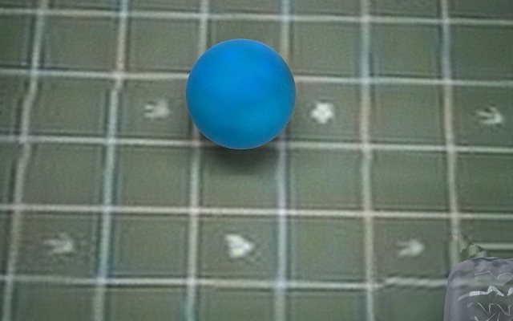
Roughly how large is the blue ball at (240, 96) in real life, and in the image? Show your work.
True span ≈ 6.3 cm
Edge pixels: (240, 38), (240, 149)
Apparent span = 149 - 38 = 111 px
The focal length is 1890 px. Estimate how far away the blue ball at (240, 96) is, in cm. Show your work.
Depth = focal length · true span / apparent span = 1890 · 6.3 / 111 = 107.3 cm
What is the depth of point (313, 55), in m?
1.15
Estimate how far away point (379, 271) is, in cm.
105.5
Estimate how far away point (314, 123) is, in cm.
111.6
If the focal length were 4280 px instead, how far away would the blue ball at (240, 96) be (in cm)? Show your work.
Depth = focal length · true span / apparent span = 4280 · 6.3 / 111 = 242.9 cm
